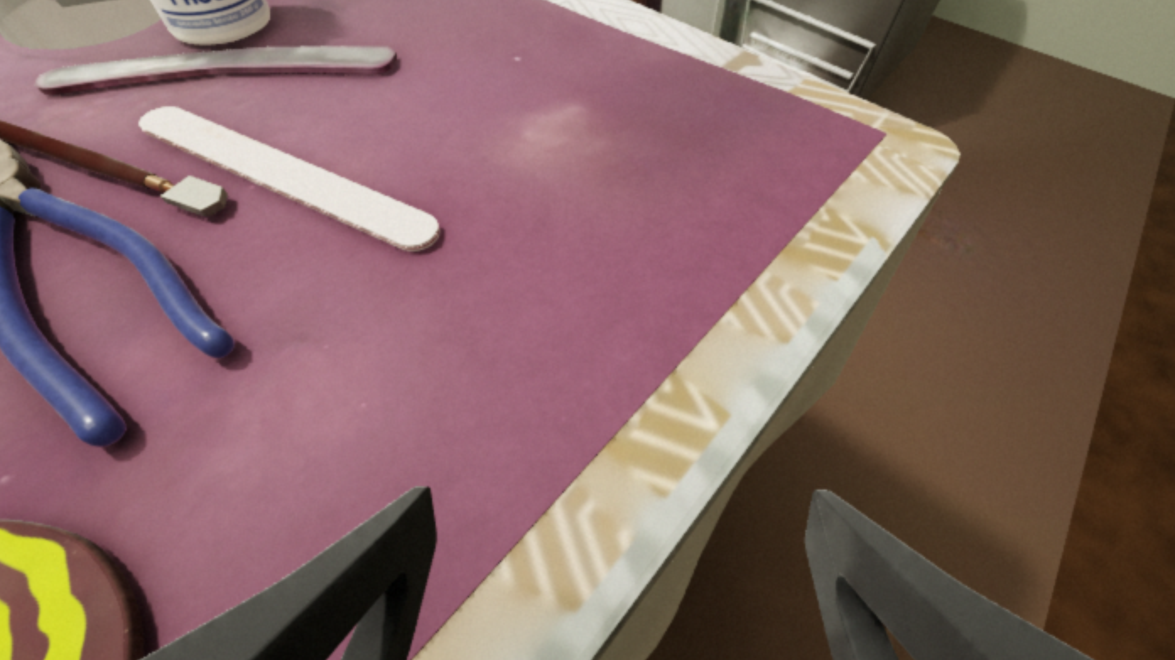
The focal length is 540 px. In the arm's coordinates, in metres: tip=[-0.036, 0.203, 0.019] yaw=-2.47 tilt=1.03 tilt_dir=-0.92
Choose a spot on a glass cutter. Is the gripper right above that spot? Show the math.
Glass cutter: pixel (196, 193)
Going straight down, the gripper lands at: (613, 574)
Gap right in the picture ~ -0.184 m
Gap up in the picture ~ 0.144 m
Picture right, in the arm's axes = (cos(yaw), sin(yaw)) = (cos(-2.47), sin(-2.47)) = (-0.783, -0.622)
Picture up, in the arm's axes = (-sin(yaw), cos(yaw)) = (0.622, -0.783)
Move = gap right * picture right + gap up * picture up = -0.184 * (-0.783, -0.622) + 0.144 * (0.622, -0.783) = (0.234, 0.002) m
New position = tip + move = (-0.036, 0.203) + (0.234, 0.002) = (0.198, 0.205) m
Length of the move = sqrt(0.234**2 + 0.002**2) = 0.234 m
Lined up (within 0.02 m)? 0.234 >= 0.02, so no
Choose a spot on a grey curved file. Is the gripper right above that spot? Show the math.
Grey curved file: pixel (223, 59)
Going straight down, the gripper lands at: (613, 574)
Gap right in the picture ~ -0.224 m
Gap up in the picture ~ 0.253 m
Picture right, in the arm's axes = (cos(yaw), sin(yaw)) = (cos(-2.47), sin(-2.47)) = (-0.783, -0.622)
Picture up, in the arm's axes = (-sin(yaw), cos(yaw)) = (0.622, -0.783)
Move = gap right * picture right + gap up * picture up = -0.224 * (-0.783, -0.622) + 0.253 * (0.622, -0.783) = (0.333, -0.059) m
New position = tip + move = (-0.036, 0.203) + (0.333, -0.059) = (0.297, 0.144) m
Length of the move = sqrt(0.333**2 + (-0.059)**2) = 0.338 m
Lined up (within 0.02 m)? 0.338 >= 0.02, so no
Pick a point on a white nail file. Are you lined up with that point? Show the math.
White nail file: pixel (318, 194)
Going straight down, the gripper lands at: (613, 574)
Gap right in the picture ~ -0.134 m
Gap up in the picture ~ 0.148 m
Picture right, in the arm's axes = (cos(yaw), sin(yaw)) = (cos(-2.47), sin(-2.47)) = (-0.783, -0.622)
Picture up, in the arm's axes = (-sin(yaw), cos(yaw)) = (0.622, -0.783)
Move = gap right * picture right + gap up * picture up = -0.134 * (-0.783, -0.622) + 0.148 * (0.622, -0.783) = (0.197, -0.033) m
New position = tip + move = (-0.036, 0.203) + (0.197, -0.033) = (0.161, 0.170) m
Length of the move = sqrt(0.197**2 + (-0.033)**2) = 0.200 m
Lined up (within 0.02 m)? 0.200 >= 0.02, so no
